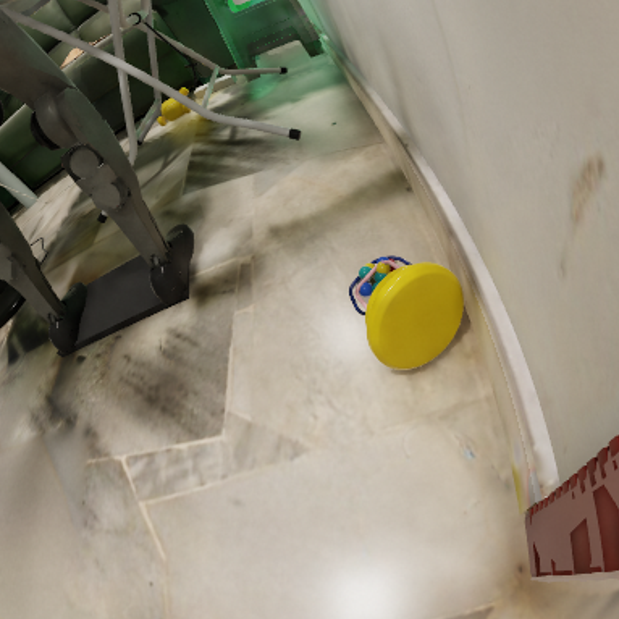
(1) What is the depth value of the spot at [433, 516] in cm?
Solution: 34.3 cm
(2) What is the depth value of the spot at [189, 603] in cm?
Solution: 34.4 cm
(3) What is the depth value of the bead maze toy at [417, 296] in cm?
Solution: 39.0 cm
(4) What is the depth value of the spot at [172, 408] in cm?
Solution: 53.0 cm
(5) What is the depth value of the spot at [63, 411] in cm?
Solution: 60.6 cm
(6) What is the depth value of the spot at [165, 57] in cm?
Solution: 137.2 cm
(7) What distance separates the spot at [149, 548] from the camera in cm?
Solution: 40.1 cm
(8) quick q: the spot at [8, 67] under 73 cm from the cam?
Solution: yes
